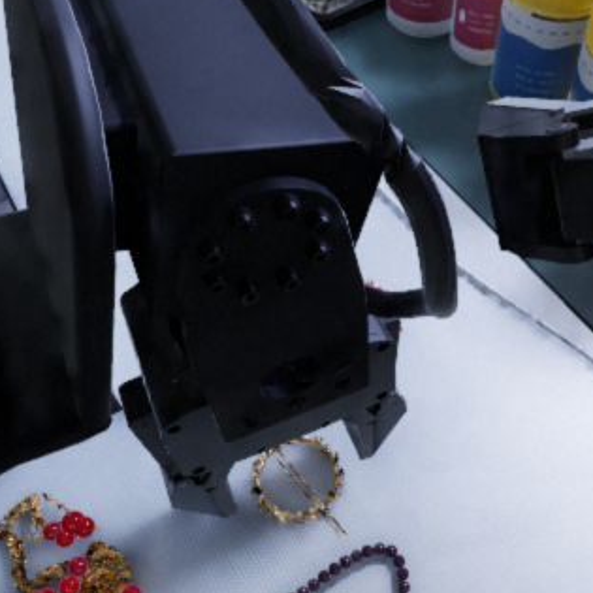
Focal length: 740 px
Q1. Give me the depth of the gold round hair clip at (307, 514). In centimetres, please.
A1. 34.3 centimeters

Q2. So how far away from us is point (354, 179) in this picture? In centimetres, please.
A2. 13.6 centimeters

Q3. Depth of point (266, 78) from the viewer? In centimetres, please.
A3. 13.4 centimeters

